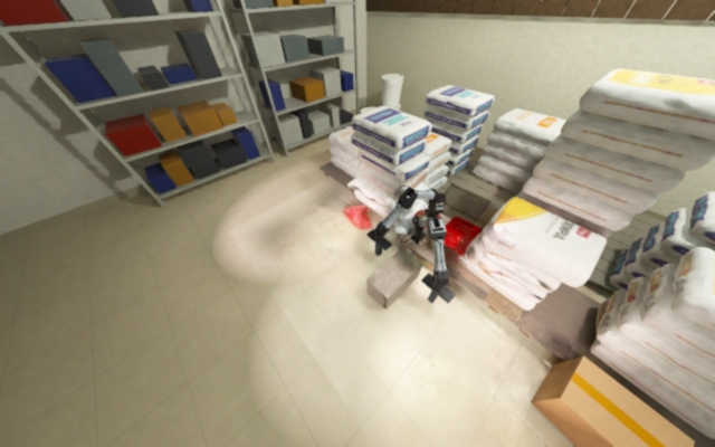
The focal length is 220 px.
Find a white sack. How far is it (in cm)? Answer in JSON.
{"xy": [392, 173], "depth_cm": 165.1}
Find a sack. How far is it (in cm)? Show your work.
Location: (381, 125)
Edges: (353, 116), (422, 139)
Apparent size = √((422 − 353)² + (139 − 116)²) = 73 px
Actual size ≈ 55.7 cm
Distance = focal length × actual size ÷ apparent size = 220 × 55.7 ÷ 73 = 167.9 cm
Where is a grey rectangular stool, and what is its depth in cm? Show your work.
Location: (377, 285)
Edges: (373, 297), (414, 255)
Apparent size = √((414 − 373)² + (297 − 255)²) = 59 px
Actual size ≈ 42.1 cm
Distance = focal length × actual size ÷ apparent size = 220 × 42.1 ÷ 59 = 157.0 cm
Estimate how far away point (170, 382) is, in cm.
126.0
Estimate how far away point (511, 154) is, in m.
2.02
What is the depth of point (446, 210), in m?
2.05
